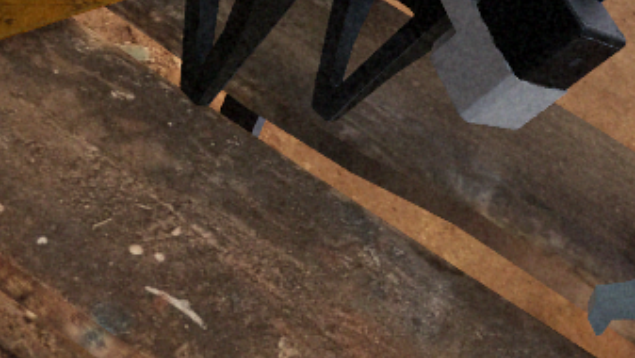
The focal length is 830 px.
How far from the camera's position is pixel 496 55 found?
0.237 meters

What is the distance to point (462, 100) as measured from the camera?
0.245 m

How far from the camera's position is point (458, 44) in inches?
9.70

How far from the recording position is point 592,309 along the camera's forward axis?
1.504 feet

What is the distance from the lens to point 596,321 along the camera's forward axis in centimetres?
46.5

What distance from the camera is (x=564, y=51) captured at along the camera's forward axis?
0.229m

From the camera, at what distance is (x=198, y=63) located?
0.988 ft

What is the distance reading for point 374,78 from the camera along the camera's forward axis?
33.7 cm
